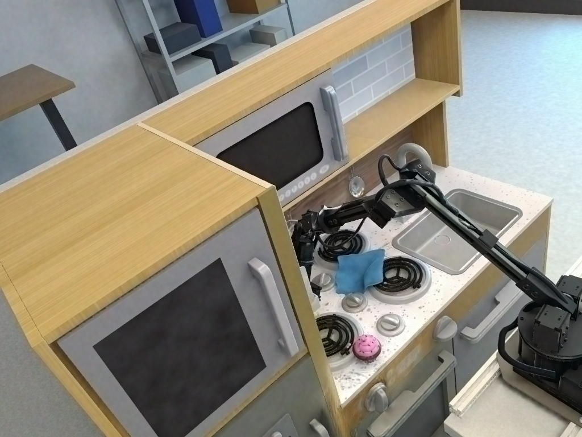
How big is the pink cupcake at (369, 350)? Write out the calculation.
Physical size: about 4.6 cm
Edge pixels: (355, 340), (377, 356)
Apparent size = sqrt((377 - 355)^2 + (356 - 340)^2) = 27 px
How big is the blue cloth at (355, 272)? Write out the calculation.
Physical size: about 10.3 cm
Edge pixels: (336, 274), (382, 270)
Apparent size = sqrt((382 - 336)^2 + (274 - 270)^2) = 46 px
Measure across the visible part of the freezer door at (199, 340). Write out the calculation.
Physical size: about 25.0 cm
Edge pixels: (105, 404), (284, 284)
Apparent size = sqrt((284 - 105)^2 + (404 - 284)^2) = 216 px
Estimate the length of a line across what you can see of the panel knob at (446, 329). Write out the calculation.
Physical size: about 5.3 cm
Edge pixels: (438, 341), (453, 320)
Apparent size = sqrt((453 - 438)^2 + (341 - 320)^2) = 26 px
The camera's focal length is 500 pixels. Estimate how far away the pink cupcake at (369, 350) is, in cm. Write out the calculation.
Depth = focal length * physical size / apparent size = 500 * 4.6 / 27 = 85.2 cm
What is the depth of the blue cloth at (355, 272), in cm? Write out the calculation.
Depth = focal length * physical size / apparent size = 500 * 10.3 / 46 = 112.0 cm
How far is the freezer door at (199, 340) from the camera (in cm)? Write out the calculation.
Depth = focal length * physical size / apparent size = 500 * 25.0 / 216 = 57.9 cm
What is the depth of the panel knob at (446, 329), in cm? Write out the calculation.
Depth = focal length * physical size / apparent size = 500 * 5.3 / 26 = 101.9 cm
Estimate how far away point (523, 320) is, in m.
0.677
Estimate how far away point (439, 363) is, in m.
1.047
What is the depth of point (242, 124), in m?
0.803
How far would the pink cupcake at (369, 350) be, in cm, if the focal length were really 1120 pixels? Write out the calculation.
Depth = focal length * physical size / apparent size = 1120 * 4.6 / 27 = 190.8 cm
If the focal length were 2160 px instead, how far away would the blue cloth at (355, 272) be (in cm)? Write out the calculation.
Depth = focal length * physical size / apparent size = 2160 * 10.3 / 46 = 483.7 cm
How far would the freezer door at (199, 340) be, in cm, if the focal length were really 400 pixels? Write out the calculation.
Depth = focal length * physical size / apparent size = 400 * 25.0 / 216 = 46.3 cm
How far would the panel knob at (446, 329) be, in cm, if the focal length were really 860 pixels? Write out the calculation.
Depth = focal length * physical size / apparent size = 860 * 5.3 / 26 = 175.3 cm
